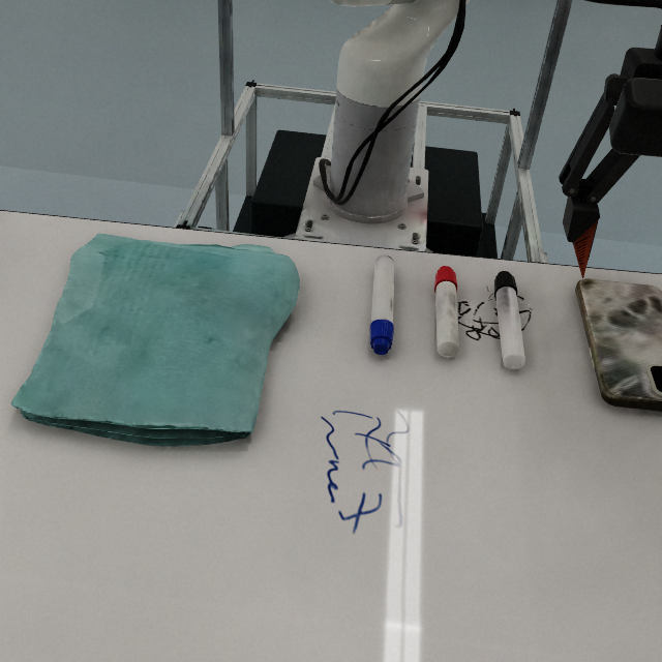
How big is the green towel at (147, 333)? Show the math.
True span ≈ 17.9 cm
Edge pixels: (53, 314), (267, 359)
Span in the image = sqrt((267 - 53)^2 + (359 - 314)^2) = 219 px
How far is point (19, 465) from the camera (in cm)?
53.8
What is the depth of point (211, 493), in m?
0.53
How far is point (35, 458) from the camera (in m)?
0.54
